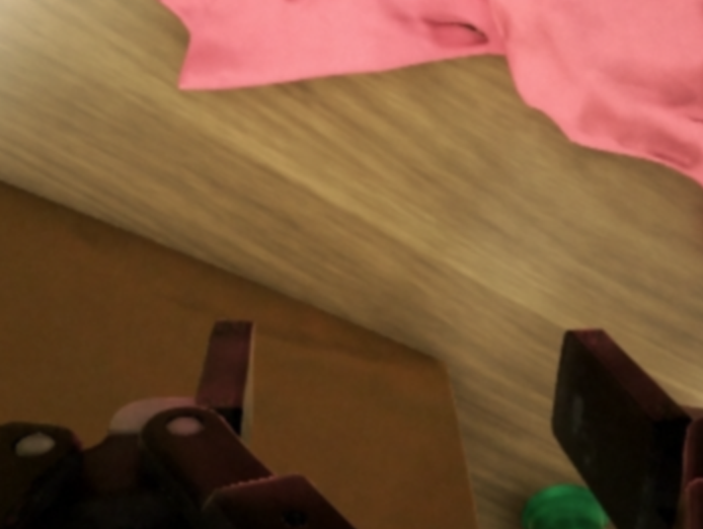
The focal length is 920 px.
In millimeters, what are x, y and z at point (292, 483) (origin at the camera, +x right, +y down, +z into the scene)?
(-6, 24, 101)

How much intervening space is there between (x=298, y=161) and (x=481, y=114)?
92 mm

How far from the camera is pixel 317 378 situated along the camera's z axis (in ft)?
1.458

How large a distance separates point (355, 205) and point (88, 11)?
0.529ft

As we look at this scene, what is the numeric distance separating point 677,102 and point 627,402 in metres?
0.315

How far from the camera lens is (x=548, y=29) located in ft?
1.268

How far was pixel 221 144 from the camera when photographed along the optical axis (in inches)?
18.09

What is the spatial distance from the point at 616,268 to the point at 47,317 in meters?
0.289

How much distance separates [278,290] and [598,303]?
0.171 metres

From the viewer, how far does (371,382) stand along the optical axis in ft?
1.524

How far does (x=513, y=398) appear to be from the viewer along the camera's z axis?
0.532 m

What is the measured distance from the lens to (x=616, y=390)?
149 mm

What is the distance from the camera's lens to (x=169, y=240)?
1.587ft

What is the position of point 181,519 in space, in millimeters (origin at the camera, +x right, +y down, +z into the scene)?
(-22, 33, 117)

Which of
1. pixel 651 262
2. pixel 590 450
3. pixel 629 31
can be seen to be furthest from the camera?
pixel 651 262

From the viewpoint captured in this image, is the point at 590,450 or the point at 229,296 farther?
the point at 229,296

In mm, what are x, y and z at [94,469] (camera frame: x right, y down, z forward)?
(-33, 27, 117)

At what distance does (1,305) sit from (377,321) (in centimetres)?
20.7

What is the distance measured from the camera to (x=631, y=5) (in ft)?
1.301

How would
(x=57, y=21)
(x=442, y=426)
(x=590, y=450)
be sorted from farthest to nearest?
(x=442, y=426), (x=57, y=21), (x=590, y=450)

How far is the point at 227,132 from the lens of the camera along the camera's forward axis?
1.498ft

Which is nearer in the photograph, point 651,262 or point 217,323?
point 217,323

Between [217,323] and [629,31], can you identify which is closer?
[217,323]
